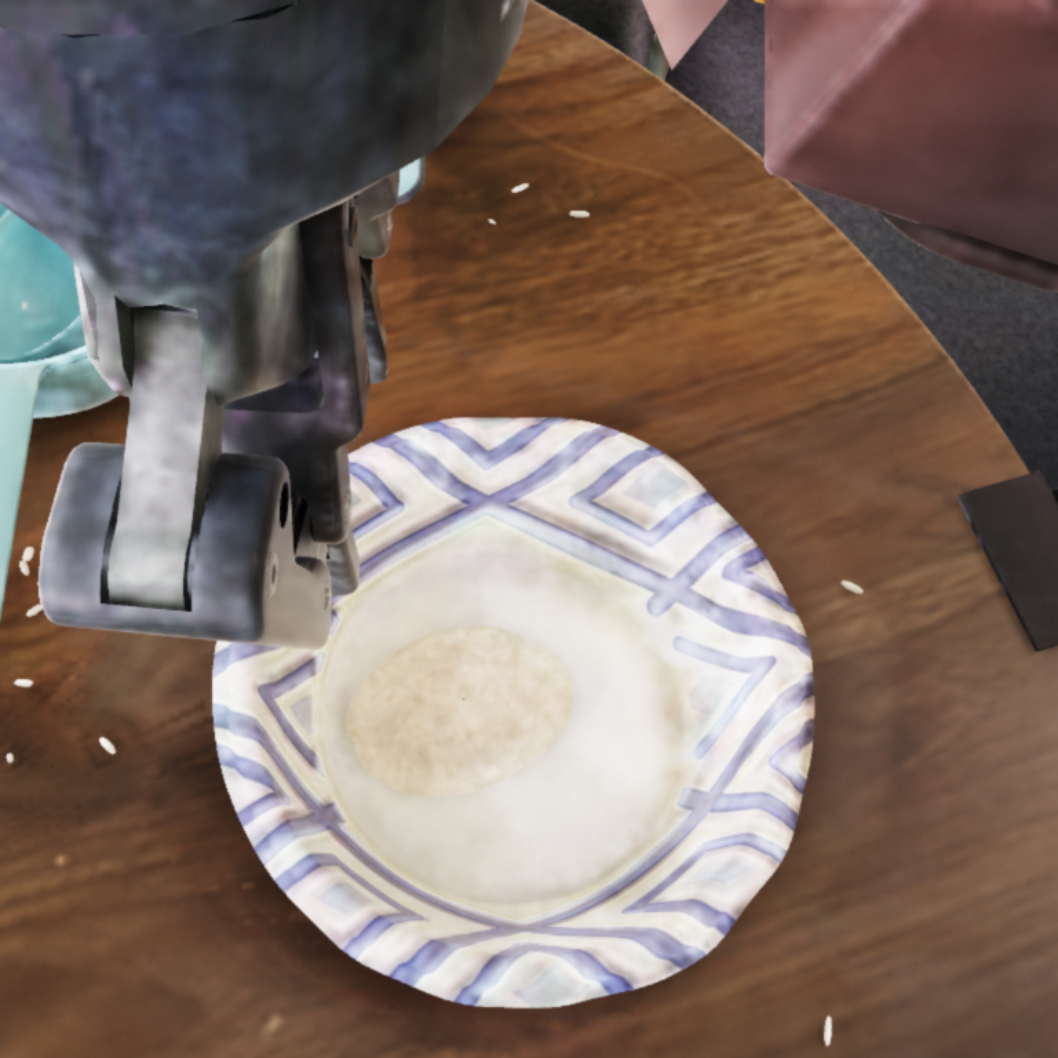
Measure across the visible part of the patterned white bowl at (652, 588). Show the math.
Real size: about 14.8 cm
Opposite edges: (353, 958), (693, 476)
Size in the image = sqrt((693 - 353)^2 + (958 - 476)^2) = 590 px
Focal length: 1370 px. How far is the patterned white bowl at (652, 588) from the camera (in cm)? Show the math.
Distance from the camera = focal length * real size / size in the image = 1370 * 14.8 / 590 = 34.4 cm
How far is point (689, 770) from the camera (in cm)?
35.9
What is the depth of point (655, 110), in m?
0.456
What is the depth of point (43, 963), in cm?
34.0
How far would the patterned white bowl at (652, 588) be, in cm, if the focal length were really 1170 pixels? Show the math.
Distance from the camera = focal length * real size / size in the image = 1170 * 14.8 / 590 = 29.3 cm
